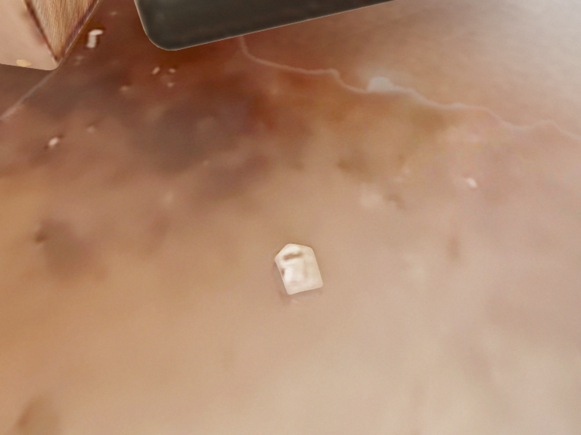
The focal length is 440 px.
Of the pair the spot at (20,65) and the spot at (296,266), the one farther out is the spot at (20,65).
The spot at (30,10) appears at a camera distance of 43.6 centimeters.
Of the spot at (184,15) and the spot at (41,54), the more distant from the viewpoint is the spot at (41,54).
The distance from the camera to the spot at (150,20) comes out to 40.6 centimeters.
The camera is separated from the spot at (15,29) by 44.8 centimeters.
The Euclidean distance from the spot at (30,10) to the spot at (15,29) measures 2.9 centimeters.
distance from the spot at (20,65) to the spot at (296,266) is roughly 38.9 centimeters
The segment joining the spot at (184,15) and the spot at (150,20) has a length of 3.2 centimeters.
